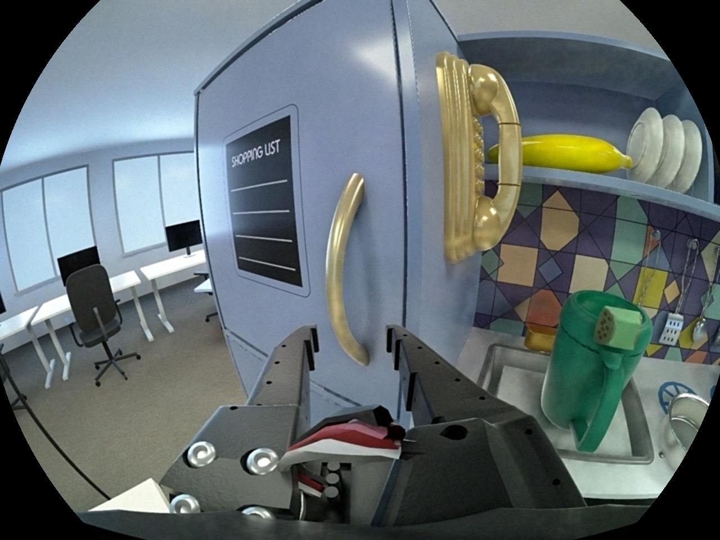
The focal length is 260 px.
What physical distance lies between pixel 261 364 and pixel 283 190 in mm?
206

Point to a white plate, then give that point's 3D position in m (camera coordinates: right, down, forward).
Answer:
[635,172], at (0.258, -0.091, 0.129)

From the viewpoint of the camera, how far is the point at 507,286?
306 mm

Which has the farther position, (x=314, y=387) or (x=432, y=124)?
(x=314, y=387)

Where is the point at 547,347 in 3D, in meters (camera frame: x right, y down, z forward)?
(0.241, 0.100, 0.262)

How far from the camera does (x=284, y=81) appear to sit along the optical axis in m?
0.144

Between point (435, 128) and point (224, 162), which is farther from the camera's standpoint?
point (224, 162)

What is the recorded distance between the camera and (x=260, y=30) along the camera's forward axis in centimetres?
13.9

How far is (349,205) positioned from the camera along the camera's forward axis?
0.425 ft

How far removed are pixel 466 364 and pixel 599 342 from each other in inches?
6.88

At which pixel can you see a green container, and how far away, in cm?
(597, 388), 12.6 cm

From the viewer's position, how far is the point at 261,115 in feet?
0.546

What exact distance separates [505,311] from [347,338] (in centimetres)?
27.1

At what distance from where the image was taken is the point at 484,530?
0.038 ft

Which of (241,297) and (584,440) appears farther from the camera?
(241,297)

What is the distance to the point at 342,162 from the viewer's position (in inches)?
5.44

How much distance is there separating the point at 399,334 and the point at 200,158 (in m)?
0.296

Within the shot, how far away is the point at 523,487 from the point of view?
0.075 ft

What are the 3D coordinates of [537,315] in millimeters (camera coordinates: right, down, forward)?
(240, 62, 289)
